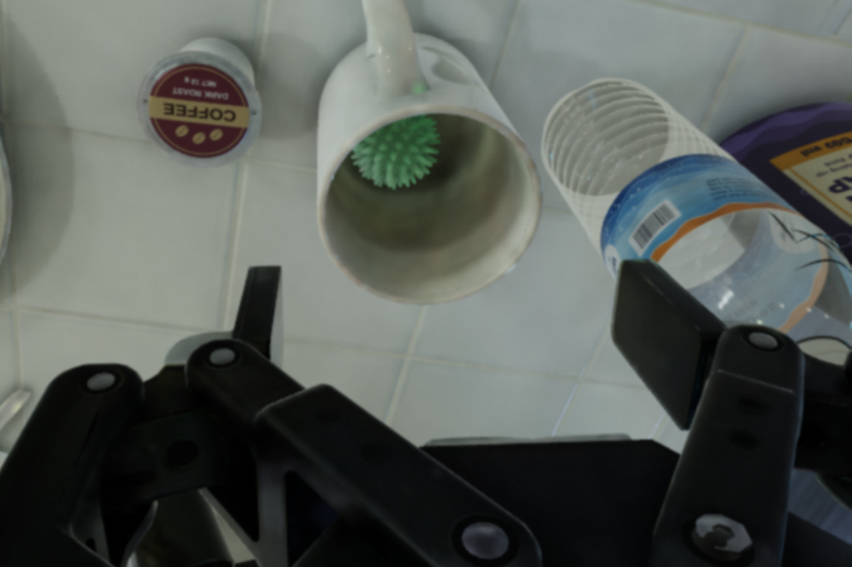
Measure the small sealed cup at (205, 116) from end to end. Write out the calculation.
Real span: about 5.0 cm
Opposite edges: (174, 53), (229, 162)
Apparent span = sqrt((229 - 174)^2 + (162 - 53)^2) = 122 px
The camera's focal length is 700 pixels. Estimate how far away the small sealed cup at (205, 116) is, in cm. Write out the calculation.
Depth = focal length * real span / apparent span = 700 * 5.0 / 122 = 28.7 cm
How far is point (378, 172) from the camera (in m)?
0.32
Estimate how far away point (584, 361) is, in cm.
43.1
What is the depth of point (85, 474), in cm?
9.1
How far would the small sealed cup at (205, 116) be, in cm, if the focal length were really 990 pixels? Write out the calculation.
Depth = focal length * real span / apparent span = 990 * 5.0 / 122 = 40.6 cm
